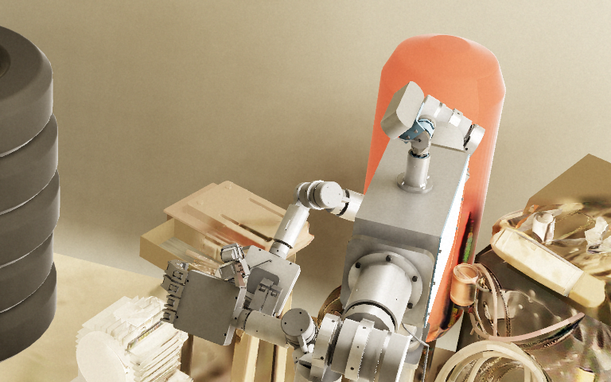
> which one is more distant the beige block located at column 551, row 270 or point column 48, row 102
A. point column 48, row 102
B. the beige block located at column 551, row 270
A. point column 48, row 102
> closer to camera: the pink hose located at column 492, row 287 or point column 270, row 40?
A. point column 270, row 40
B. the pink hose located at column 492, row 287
B. the pink hose located at column 492, row 287
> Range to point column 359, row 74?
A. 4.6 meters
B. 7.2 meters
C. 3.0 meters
A. 4.6 meters
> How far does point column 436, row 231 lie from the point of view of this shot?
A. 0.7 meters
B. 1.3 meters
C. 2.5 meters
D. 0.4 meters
C. 2.5 meters
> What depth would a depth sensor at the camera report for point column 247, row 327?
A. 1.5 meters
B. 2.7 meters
B. 2.7 meters
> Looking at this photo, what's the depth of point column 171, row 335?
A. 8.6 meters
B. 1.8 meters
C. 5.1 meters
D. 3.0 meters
D. 3.0 meters
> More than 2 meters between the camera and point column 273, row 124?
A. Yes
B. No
A. Yes
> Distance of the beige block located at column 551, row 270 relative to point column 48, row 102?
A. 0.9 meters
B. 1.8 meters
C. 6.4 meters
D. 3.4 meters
B. 1.8 meters
